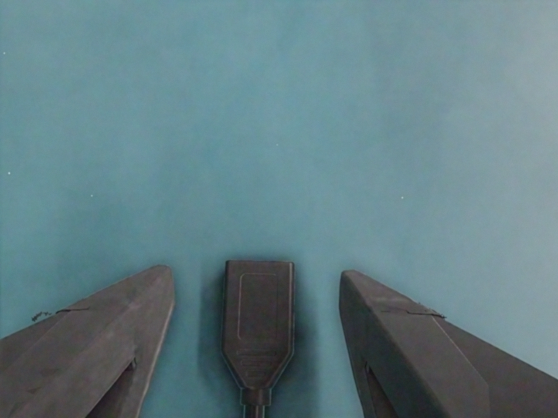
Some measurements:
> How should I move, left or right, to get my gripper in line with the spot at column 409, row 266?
Right.
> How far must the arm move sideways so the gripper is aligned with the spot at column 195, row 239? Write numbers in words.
Left eighteen millimetres.
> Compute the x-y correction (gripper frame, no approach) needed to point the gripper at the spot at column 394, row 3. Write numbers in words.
Right thirty-nine millimetres; up forty-five millimetres.
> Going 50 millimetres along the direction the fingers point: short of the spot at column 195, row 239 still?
No.
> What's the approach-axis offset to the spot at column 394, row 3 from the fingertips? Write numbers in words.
Eighty-one millimetres.
